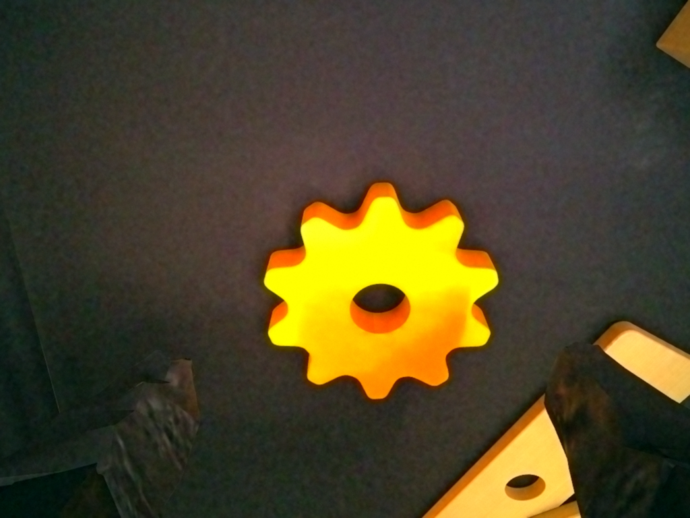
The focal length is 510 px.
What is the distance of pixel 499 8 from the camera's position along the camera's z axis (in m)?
0.094

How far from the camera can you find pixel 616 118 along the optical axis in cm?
10.4

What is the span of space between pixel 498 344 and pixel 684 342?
0.047 metres

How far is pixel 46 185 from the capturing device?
111 millimetres

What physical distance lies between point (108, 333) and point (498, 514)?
12.5 cm

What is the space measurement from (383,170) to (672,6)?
6.1cm

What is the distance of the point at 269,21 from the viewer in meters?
0.096

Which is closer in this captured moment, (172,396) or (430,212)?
(172,396)

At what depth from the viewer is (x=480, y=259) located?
11.4 centimetres

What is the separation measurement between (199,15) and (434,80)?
46mm

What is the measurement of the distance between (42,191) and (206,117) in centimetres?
4.1

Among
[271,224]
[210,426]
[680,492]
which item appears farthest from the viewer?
[210,426]

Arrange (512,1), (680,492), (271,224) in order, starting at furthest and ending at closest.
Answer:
(271,224)
(512,1)
(680,492)

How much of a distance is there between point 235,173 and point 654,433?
0.287ft

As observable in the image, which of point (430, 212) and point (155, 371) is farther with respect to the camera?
point (430, 212)

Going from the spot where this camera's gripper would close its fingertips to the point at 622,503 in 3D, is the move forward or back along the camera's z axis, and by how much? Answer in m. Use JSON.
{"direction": "back", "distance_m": 0.024}

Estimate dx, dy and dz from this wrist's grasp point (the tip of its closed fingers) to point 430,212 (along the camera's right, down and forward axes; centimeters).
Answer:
(1.3, -2.9, 1.8)

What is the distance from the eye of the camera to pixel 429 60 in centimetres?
9.9

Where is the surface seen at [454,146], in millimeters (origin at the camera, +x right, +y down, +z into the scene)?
(23, -23, 107)

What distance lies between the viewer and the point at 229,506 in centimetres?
16.3

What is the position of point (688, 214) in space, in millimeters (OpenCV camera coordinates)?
(77, -10, 113)

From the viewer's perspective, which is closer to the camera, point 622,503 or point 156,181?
point 622,503

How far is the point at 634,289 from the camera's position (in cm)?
12.3

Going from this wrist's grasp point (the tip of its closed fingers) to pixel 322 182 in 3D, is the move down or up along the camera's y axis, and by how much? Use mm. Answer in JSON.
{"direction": "up", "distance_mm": 36}

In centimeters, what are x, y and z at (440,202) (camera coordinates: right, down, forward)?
(2.1, -1.2, 11.1)

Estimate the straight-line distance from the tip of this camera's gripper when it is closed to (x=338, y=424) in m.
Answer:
0.060

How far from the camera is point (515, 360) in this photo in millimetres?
134
